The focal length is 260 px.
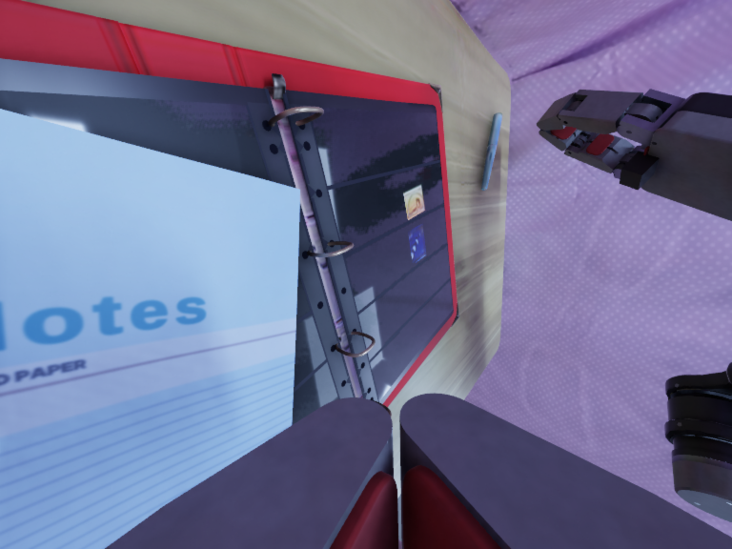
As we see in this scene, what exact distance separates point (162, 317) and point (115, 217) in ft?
0.148

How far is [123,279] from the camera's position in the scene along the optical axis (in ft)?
0.346

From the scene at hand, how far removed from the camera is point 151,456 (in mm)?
118

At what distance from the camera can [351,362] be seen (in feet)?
0.746

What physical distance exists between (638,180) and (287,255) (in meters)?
0.430

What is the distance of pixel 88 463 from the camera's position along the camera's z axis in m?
0.103

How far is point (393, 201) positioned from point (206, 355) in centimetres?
19.7

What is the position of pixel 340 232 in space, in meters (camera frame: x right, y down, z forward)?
(-0.020, -0.033, 0.201)

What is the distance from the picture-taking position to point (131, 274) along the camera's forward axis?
4.22 inches

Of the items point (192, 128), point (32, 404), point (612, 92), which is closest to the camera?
point (32, 404)

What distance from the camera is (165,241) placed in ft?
0.377

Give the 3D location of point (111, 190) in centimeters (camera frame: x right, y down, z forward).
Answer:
(-9.9, -3.3, 10.1)

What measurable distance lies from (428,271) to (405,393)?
15.4 centimetres

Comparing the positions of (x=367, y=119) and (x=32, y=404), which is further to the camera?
(x=367, y=119)

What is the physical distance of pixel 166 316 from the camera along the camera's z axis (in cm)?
11.8

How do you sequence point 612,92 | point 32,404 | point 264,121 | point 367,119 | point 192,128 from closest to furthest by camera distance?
point 32,404 → point 192,128 → point 264,121 → point 367,119 → point 612,92

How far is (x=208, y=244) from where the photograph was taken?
0.417ft

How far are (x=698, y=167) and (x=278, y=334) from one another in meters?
0.453

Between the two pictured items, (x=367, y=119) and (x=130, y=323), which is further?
(x=367, y=119)

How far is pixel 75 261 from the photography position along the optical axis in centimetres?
9.5

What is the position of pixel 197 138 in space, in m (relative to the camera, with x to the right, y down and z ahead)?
(-0.081, -0.065, 0.124)

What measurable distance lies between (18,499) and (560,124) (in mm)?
566

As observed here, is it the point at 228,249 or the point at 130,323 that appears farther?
the point at 228,249
